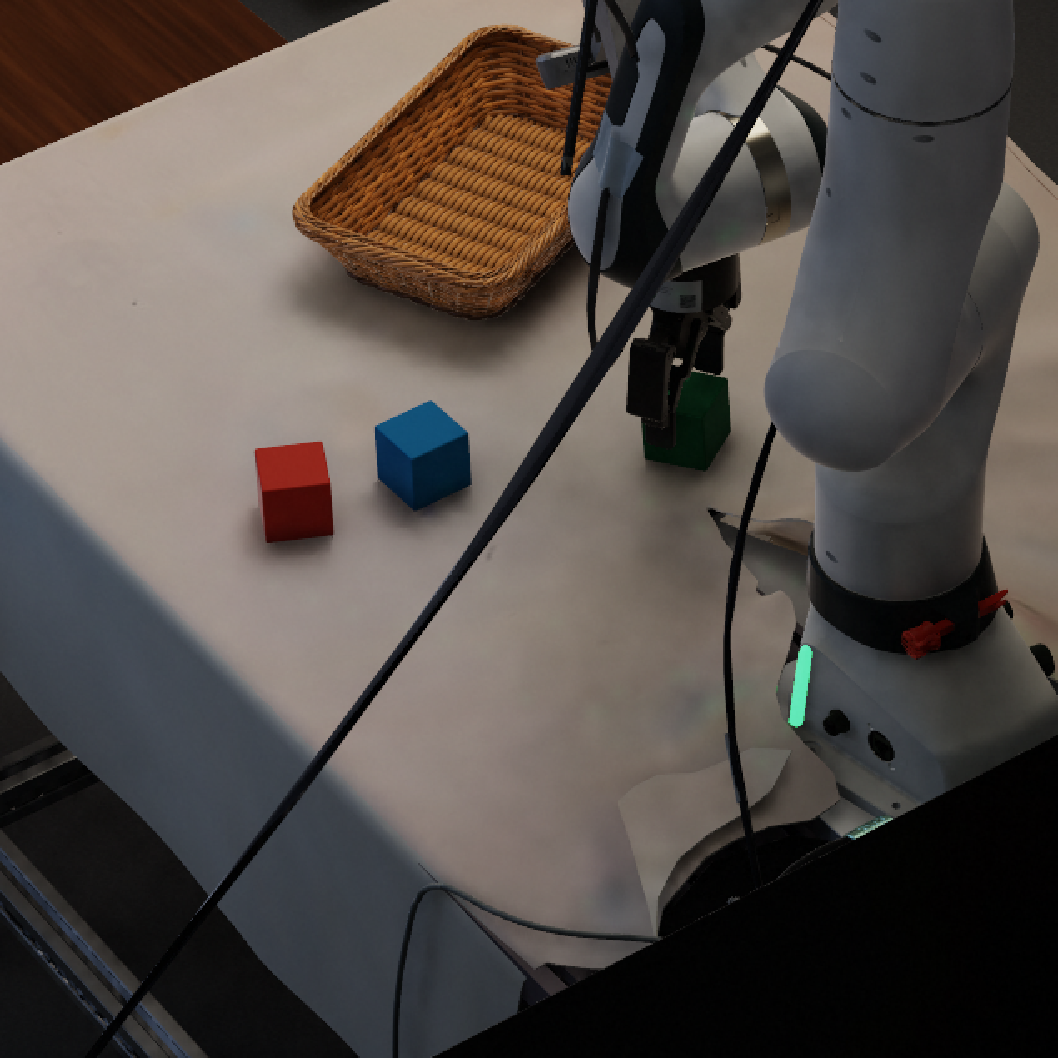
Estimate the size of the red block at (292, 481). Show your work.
Real span ≈ 6.8 cm
Edge pixels: (288, 445), (300, 539)
Apparent span = √((300 - 288)² + (539 - 445)²) = 95 px
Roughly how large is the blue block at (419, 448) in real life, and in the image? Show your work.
Real span ≈ 6.7 cm
Edge pixels: (403, 412), (442, 497)
Apparent span = √((442 - 403)² + (497 - 412)²) = 94 px
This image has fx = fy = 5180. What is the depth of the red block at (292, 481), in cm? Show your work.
Distance from the camera = focal length · real span / apparent span = 5180 · 6.8 / 95 = 370.8 cm
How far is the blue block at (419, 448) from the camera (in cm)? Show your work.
Distance from the camera = focal length · real span / apparent span = 5180 · 6.7 / 94 = 369.2 cm
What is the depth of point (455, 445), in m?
3.710
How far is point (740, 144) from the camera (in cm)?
320.2
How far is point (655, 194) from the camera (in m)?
3.408
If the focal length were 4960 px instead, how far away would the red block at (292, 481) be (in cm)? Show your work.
Distance from the camera = focal length · real span / apparent span = 4960 · 6.8 / 95 = 355.0 cm
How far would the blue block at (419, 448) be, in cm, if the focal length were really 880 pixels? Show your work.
Distance from the camera = focal length · real span / apparent span = 880 · 6.7 / 94 = 62.7 cm
